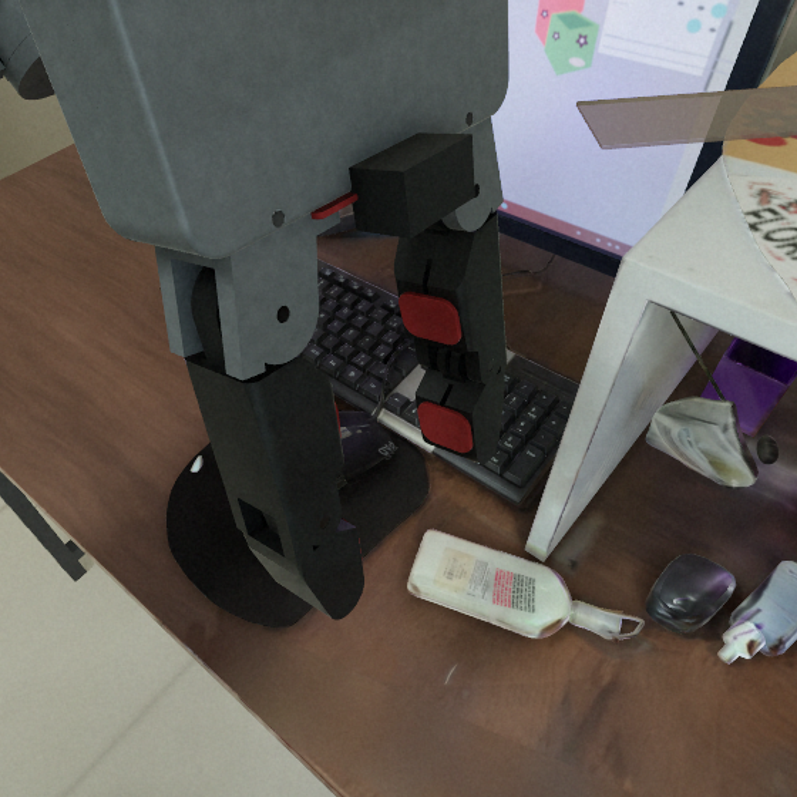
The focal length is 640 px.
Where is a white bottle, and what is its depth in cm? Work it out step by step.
Pixel: (458, 574)
Edge pixels: (415, 557), (570, 613)
Size in the image = √((570 - 415)² + (613 - 557)²) = 165 px
Physical size ≈ 10.7 cm
Depth = focal length · physical size / size in the image = 640 · 10.7 / 165 = 41.5 cm
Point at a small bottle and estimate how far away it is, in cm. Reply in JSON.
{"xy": [776, 612], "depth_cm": 40.6}
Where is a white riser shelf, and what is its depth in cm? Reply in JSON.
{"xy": [661, 278], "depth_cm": 26.7}
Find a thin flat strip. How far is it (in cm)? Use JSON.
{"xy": [783, 104], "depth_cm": 34.1}
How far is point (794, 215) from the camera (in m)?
0.281
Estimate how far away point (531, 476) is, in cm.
49.9
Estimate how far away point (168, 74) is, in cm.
15.8
